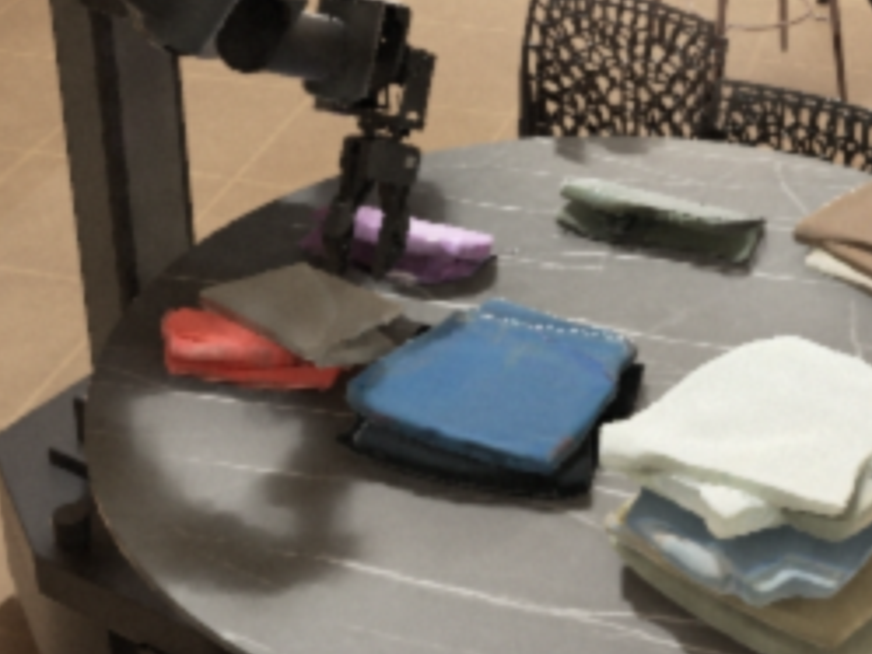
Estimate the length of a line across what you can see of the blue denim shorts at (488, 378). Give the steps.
Real span ≈ 25.2 cm
Endpoints: (392, 351), (601, 411)
Span in pixels = √((601 − 392)² + (411 − 351)²) = 217 px
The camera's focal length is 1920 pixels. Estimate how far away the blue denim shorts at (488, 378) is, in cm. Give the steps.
Distance from the camera = focal length × real span / span in pixels = 1920 × 25.2 / 217 = 223.0 cm
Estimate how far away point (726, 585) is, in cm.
178.0
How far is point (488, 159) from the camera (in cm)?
275.5
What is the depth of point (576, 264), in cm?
248.4
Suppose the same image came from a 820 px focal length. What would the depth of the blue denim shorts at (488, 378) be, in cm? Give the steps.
Distance from the camera = focal length × real span / span in pixels = 820 × 25.2 / 217 = 95.2 cm
